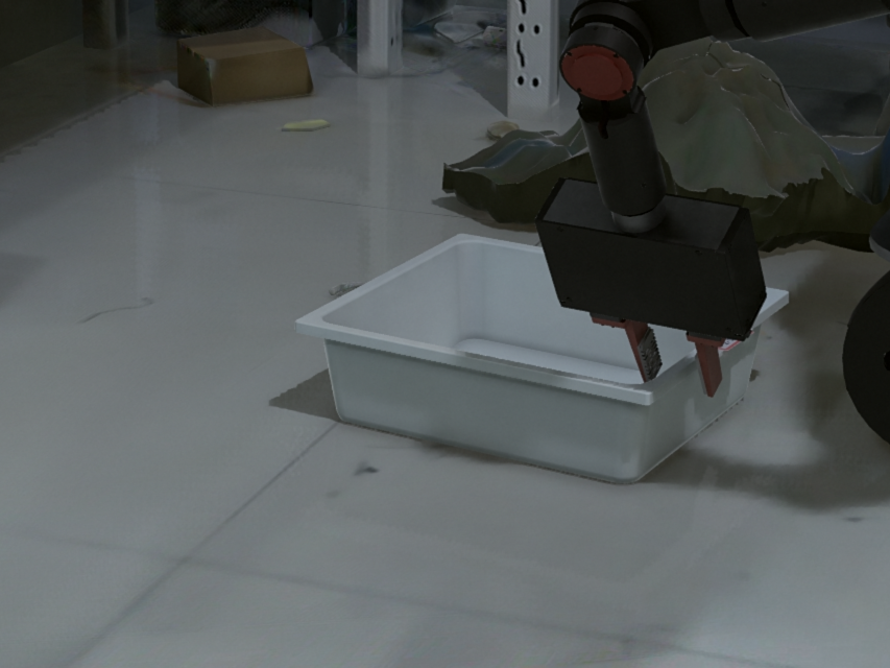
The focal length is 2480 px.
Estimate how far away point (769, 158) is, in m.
2.193
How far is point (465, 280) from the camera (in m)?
2.047
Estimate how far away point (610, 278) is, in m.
1.687
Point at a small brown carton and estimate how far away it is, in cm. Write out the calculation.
Pixel: (220, 73)
Edge pixels: (177, 74), (306, 57)
Span in the image = sqrt((306 - 177)^2 + (74 - 57)^2) = 130 px
True span ≈ 15.3 cm
Depth = focal length * true span / span in the image = 2480 * 15.3 / 130 = 291.9 cm
